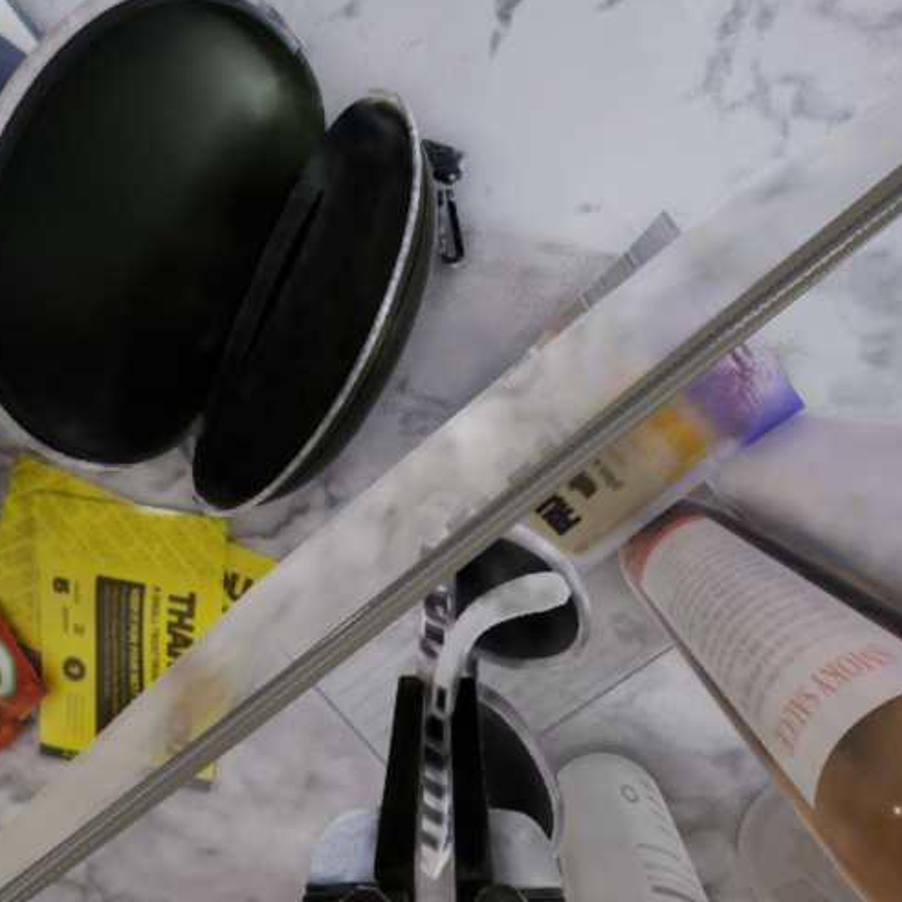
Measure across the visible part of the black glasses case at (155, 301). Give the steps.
Actual span ≈ 16.2 cm
Opposite edges: (59, 461), (304, 57)
Span in pixels = sqrt((304 - 59)^2 + (461 - 57)^2) = 472 px
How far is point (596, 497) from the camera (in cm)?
13.8
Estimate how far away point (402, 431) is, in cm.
16.4
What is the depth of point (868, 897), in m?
0.061
